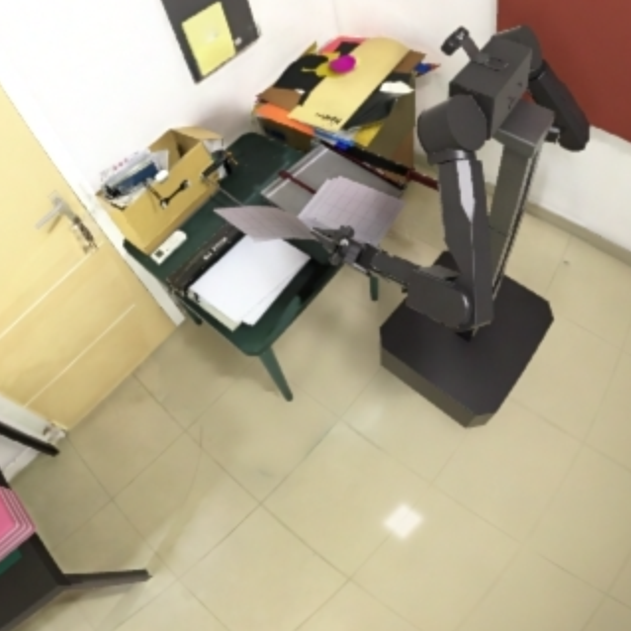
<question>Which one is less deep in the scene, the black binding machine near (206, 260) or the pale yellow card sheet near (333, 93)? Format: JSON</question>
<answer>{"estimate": "black binding machine"}</answer>
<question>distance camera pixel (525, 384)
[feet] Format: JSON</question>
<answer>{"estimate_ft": 6.3}</answer>
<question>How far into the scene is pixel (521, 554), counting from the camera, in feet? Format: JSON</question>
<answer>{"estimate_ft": 5.2}</answer>
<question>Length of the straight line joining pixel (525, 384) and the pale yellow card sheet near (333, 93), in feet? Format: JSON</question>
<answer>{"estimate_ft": 5.1}</answer>
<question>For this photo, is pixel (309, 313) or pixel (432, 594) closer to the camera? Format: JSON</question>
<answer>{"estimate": "pixel (432, 594)"}</answer>
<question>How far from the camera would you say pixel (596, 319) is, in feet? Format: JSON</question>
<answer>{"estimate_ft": 6.5}</answer>
